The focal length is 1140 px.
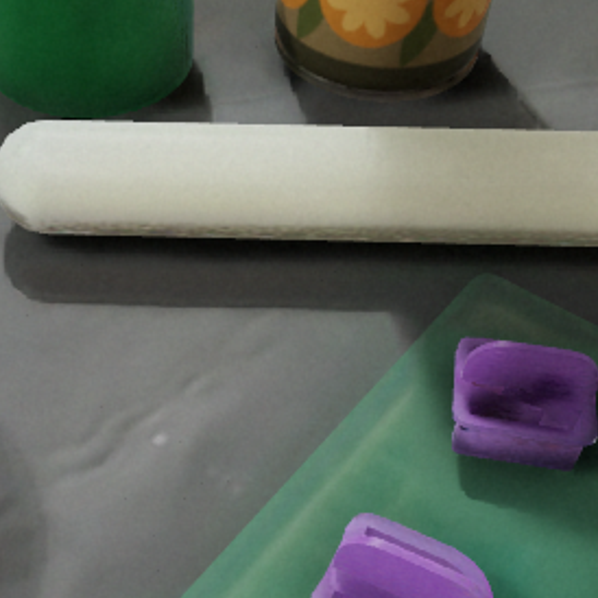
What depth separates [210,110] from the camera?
30.8 cm

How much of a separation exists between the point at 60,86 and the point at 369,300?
0.329 ft

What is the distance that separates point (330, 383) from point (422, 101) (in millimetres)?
104

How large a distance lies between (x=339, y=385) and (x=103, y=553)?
64mm

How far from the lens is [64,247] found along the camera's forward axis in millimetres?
267

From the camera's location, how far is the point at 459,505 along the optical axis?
8.80 inches

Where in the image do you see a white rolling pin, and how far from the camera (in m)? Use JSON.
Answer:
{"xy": [142, 162], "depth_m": 0.253}

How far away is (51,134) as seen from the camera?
254 millimetres

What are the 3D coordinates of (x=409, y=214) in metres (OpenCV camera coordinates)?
(0.024, -0.018, 0.261)

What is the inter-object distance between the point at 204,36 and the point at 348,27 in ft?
0.167

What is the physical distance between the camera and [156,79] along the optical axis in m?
0.303

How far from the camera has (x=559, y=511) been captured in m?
0.225

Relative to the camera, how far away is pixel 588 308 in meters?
0.268

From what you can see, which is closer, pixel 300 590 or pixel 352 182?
pixel 300 590

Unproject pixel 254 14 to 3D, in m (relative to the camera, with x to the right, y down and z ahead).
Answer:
(-0.014, -0.083, 0.341)

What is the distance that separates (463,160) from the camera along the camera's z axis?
0.853ft
